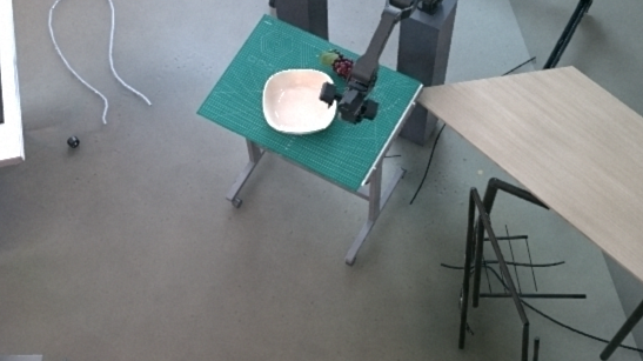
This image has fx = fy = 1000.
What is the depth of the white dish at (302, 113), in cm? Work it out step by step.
Actual span ≈ 21.7 cm
Opposite edges: (299, 69), (299, 133)
Span in the image = 133 − 69 = 64 px
Depth = focal length × actual span ÷ span in the image = 1000 × 21.7 ÷ 64 = 339.1 cm
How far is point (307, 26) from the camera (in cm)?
370.8
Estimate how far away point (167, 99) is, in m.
4.206
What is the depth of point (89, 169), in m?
4.086
